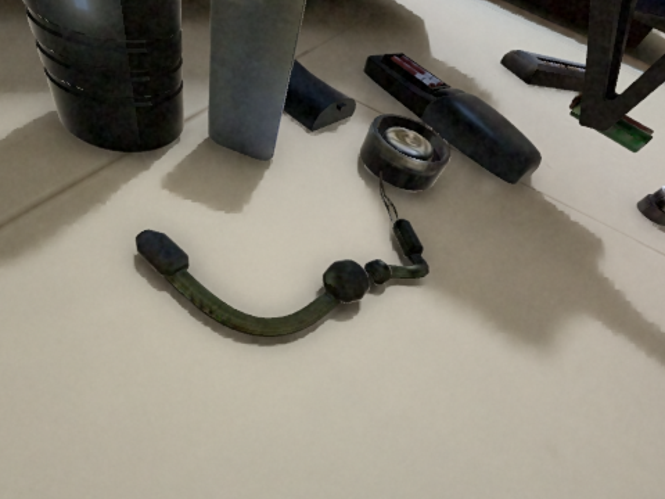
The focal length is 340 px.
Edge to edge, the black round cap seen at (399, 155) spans 4.7 cm.
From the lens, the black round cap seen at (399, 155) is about 17.9 cm away.
